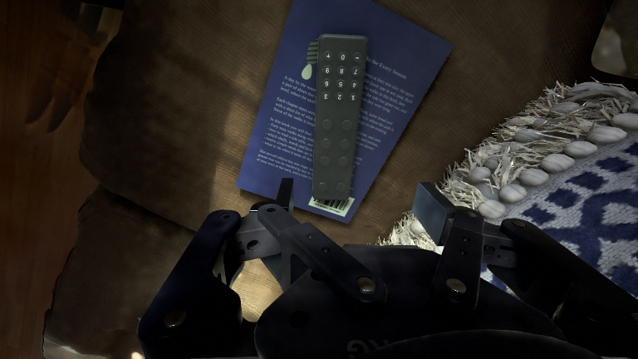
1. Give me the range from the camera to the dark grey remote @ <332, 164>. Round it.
Approximately 0.28 meters.
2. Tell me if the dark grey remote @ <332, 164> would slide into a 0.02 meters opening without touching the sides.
No.
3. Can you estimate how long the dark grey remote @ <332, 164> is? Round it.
Approximately 0.17 meters.
